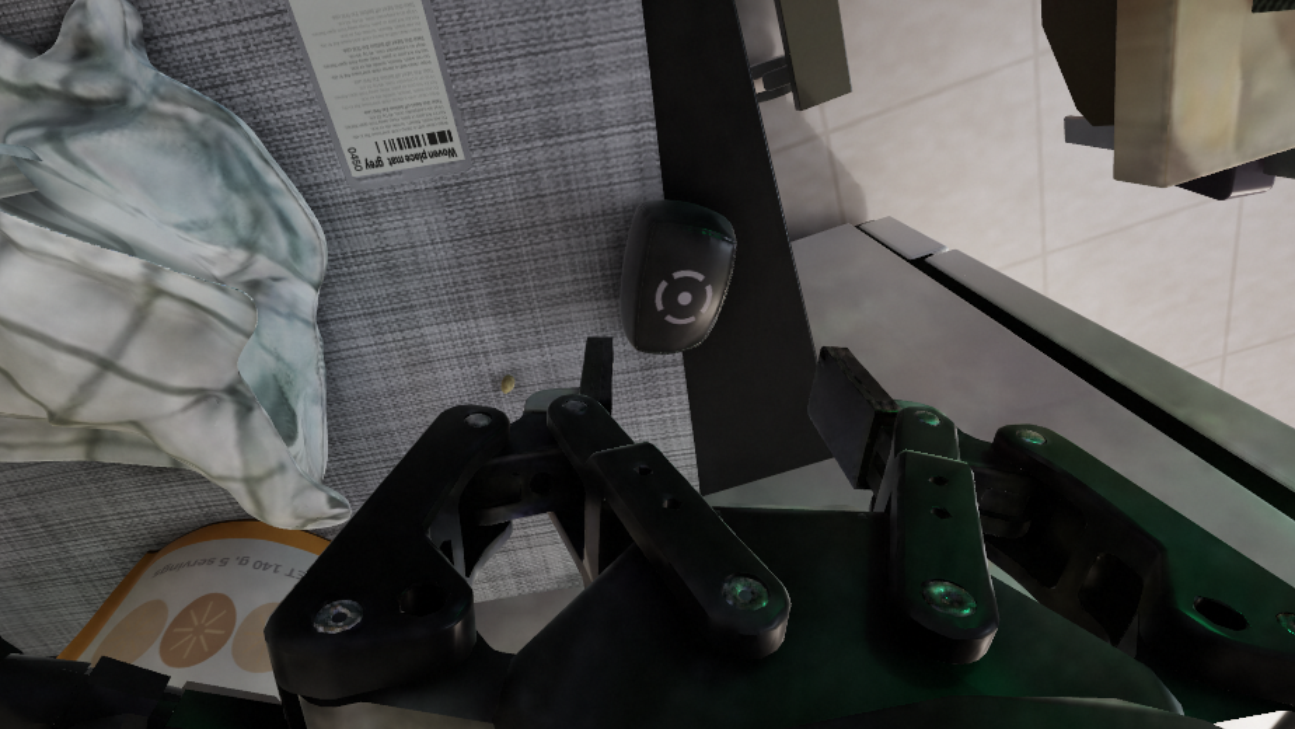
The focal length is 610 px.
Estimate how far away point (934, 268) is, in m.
0.750
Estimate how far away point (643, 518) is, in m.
0.086
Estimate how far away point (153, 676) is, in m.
0.078
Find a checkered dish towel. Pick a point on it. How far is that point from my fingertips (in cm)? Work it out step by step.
Where the fingertips would meet: at (711, 368), depth ~ 17.3 cm
Checkered dish towel: at (49, 304), depth ~ 18.9 cm
Ahead = object depth - fingertip depth = 18.9 - 17.3 = 1.6 cm
Right of the fingertips ~ -20.2 cm
Down from the fingertips ~ -2.0 cm
Distance = sqrt(ahead**2 + right**2 + down**2) = sqrt(1.6**2 + (-20.2)**2 + (-2.0)**2) = 20.4 cm
